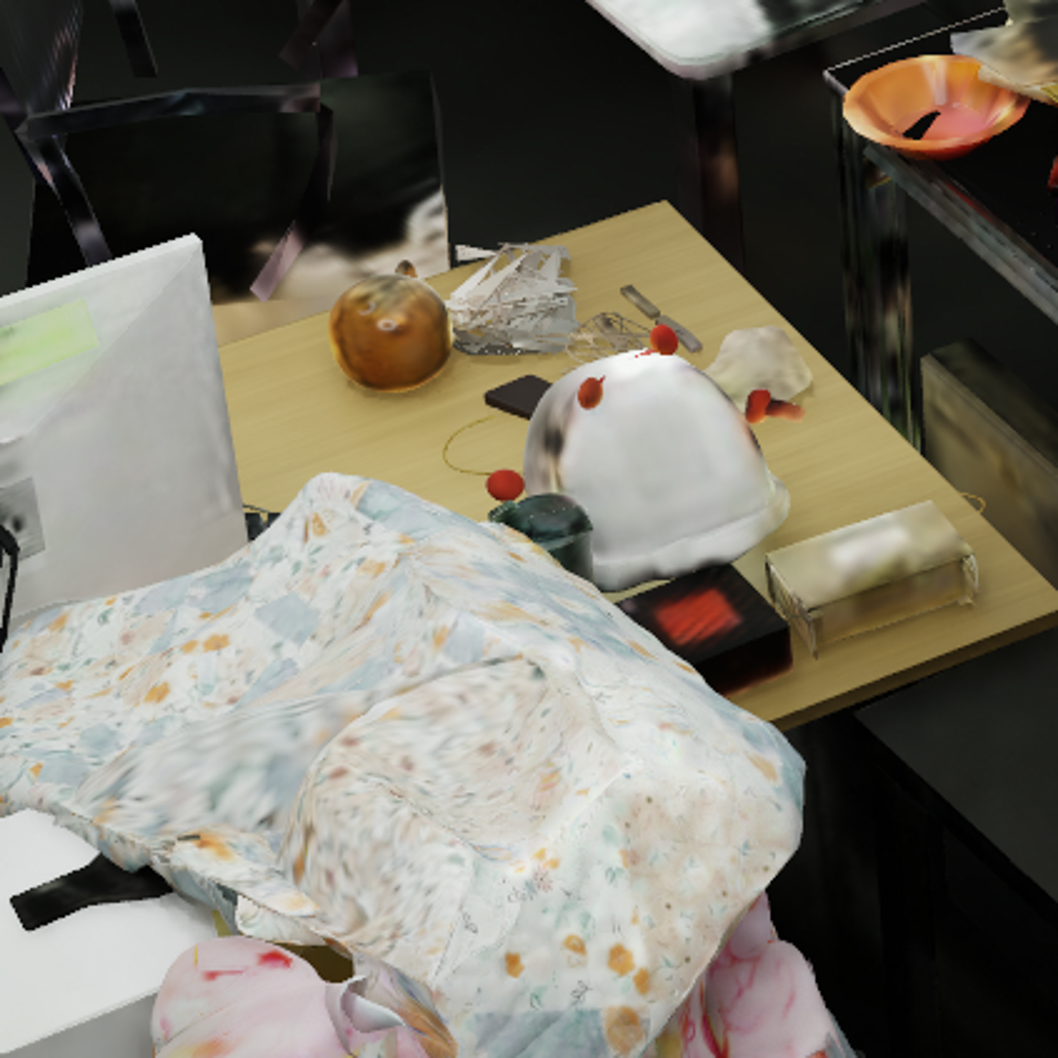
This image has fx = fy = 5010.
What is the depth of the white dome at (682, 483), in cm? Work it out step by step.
Real span ≈ 22.4 cm
Edge pixels: (560, 378), (755, 546)
Span in the image = √((755 − 560)² + (546 − 378)²) = 257 px
Distance = focal length × real span / span in the image = 5010 × 22.4 / 257 = 436.7 cm
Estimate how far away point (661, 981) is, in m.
3.449
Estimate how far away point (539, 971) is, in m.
3.380
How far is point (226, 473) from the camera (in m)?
4.092
